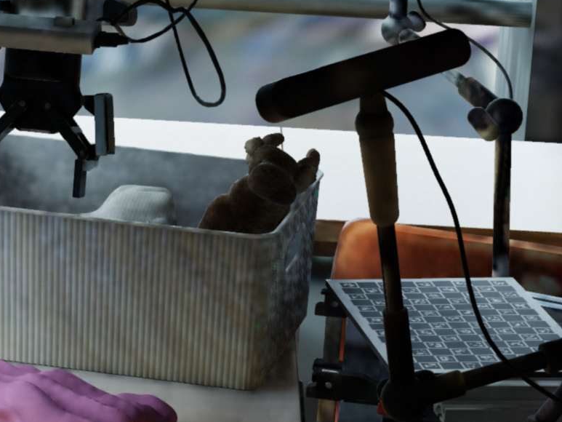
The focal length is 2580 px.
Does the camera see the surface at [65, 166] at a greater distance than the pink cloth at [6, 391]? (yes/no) Yes
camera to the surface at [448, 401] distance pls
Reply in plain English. Maybe 2.38 meters.
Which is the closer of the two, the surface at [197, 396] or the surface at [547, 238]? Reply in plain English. Looks like the surface at [197, 396].
